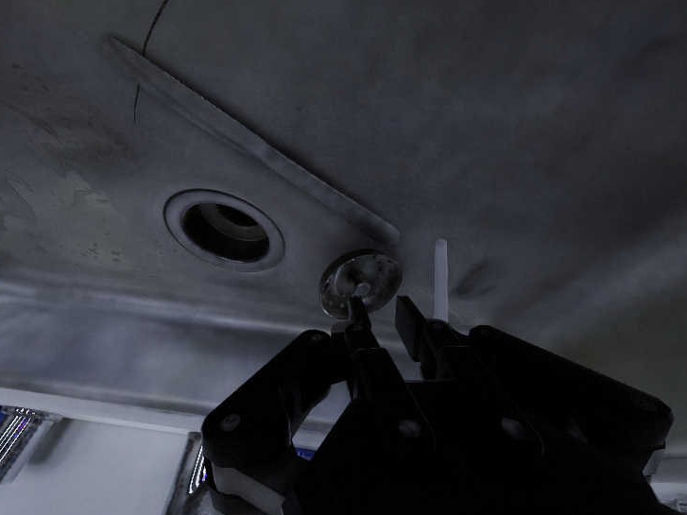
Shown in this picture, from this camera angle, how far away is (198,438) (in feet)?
0.963

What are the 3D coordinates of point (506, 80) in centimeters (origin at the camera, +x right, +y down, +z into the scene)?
(8.0, -8.7, 13.6)

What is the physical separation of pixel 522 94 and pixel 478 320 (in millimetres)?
249

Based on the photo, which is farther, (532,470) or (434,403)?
(434,403)

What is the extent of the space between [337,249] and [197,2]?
0.602 feet

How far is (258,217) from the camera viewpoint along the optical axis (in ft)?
0.793

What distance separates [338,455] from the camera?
0.067 metres

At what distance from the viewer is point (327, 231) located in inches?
9.45

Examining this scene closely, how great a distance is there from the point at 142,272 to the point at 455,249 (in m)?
0.342

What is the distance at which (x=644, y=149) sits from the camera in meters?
0.154

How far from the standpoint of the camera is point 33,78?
0.516 ft

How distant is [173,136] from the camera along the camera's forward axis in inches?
7.17

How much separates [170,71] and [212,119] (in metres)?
0.029

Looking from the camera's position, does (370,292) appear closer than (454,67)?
No

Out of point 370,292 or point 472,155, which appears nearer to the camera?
point 472,155

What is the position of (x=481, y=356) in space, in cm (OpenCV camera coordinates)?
(5.8, 4.2, 11.7)

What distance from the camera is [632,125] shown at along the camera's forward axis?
0.145 meters

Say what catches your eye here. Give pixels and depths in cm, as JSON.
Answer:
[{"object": "utensil", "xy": [211, 116], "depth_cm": 16.4}, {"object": "metal sink strainer", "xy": [344, 272], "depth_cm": 25.0}]
